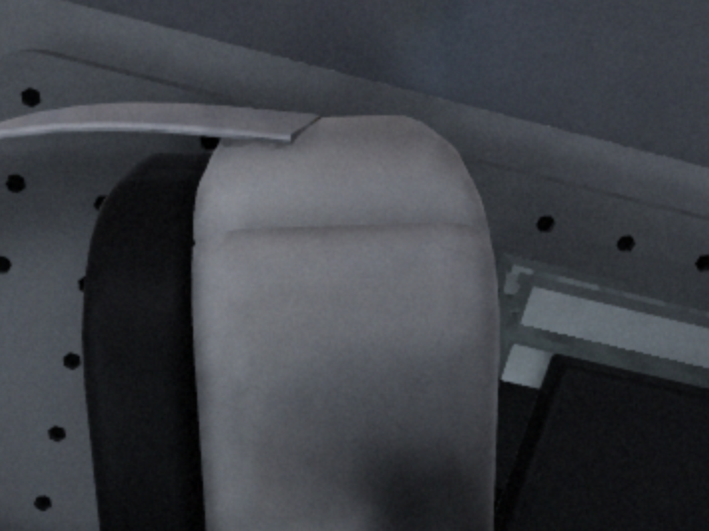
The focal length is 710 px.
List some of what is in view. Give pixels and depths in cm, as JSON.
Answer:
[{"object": "headset", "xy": [329, 368], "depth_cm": 11.9}]

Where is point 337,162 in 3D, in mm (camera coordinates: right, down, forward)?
(-3, -20, 128)

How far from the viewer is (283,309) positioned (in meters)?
0.117

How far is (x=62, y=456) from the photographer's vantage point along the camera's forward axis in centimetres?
22.5

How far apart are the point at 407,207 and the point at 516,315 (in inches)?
3.41

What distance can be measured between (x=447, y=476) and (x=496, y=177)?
10.3cm

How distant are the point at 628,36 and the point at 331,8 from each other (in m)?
0.089

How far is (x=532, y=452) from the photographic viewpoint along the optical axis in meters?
0.195

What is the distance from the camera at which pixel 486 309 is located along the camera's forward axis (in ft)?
0.402

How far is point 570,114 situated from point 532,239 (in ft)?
0.132

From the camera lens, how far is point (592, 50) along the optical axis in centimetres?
20.9

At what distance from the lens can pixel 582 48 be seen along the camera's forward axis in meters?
0.208

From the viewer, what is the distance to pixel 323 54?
0.202 metres

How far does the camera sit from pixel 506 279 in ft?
0.682

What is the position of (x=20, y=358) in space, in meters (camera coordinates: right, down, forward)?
(-0.101, 0.027, 0.213)
